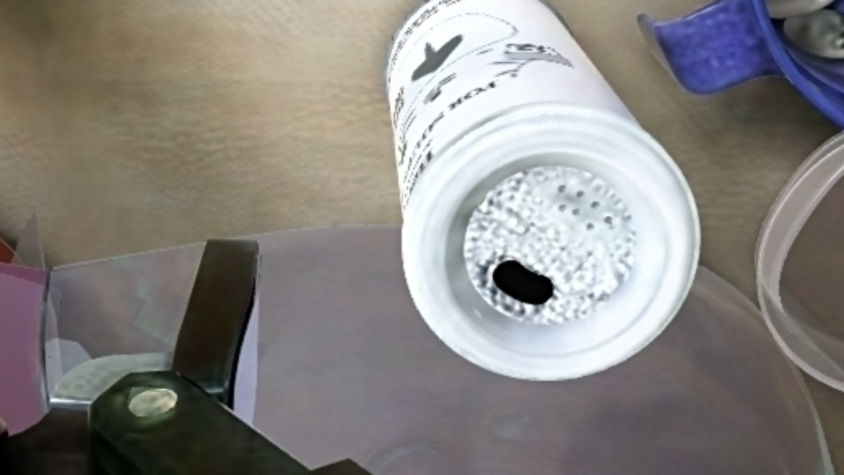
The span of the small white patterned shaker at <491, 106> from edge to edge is five centimetres.
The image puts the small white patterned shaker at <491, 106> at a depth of twenty centimetres.
